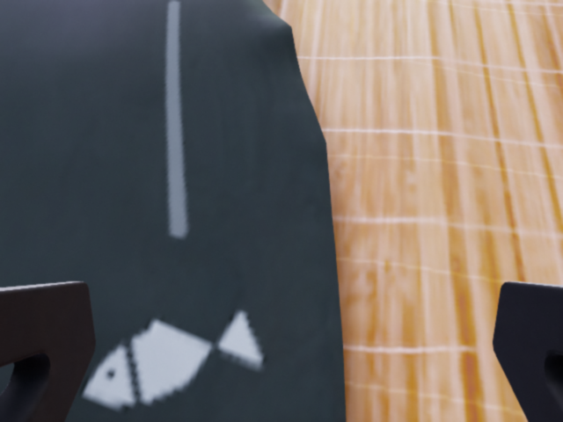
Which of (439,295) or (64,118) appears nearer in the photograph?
(439,295)

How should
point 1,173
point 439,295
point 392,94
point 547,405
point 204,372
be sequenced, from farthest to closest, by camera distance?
1. point 392,94
2. point 1,173
3. point 439,295
4. point 204,372
5. point 547,405

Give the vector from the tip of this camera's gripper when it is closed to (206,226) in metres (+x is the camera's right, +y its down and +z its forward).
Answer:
(-0.033, -0.013, 0.088)

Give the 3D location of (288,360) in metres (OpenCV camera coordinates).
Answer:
(0.002, 0.049, 0.134)

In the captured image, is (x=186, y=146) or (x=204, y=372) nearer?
(x=204, y=372)

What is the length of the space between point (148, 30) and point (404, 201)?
0.534 ft

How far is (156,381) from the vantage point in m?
0.137

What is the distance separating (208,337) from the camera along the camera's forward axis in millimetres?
142

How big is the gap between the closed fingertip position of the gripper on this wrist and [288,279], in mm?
73

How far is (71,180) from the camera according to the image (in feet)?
0.586

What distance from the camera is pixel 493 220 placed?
178 mm

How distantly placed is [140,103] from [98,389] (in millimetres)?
128

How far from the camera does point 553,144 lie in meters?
0.198

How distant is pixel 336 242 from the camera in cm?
17.6

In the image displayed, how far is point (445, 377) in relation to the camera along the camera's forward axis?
0.148 meters

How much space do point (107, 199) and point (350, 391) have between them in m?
0.125

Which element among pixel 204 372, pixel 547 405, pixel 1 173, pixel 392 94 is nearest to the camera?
pixel 547 405

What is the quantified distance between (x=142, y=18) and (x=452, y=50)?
0.173 metres

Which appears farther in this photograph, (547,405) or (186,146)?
(186,146)

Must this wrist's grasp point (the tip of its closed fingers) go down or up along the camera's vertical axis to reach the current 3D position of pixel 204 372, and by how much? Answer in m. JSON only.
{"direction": "down", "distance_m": 0.035}

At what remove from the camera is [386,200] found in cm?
18.3

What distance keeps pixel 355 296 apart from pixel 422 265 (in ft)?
0.102

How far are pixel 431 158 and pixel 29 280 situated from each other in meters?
0.180

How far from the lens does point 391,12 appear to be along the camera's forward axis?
23.8 cm

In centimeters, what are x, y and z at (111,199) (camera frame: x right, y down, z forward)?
(-7.3, -0.5, 17.3)

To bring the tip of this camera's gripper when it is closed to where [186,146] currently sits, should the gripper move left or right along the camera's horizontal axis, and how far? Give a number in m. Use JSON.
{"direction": "left", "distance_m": 0.046}

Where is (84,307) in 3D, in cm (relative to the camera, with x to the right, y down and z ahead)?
(-3.6, 1.7, 7.3)
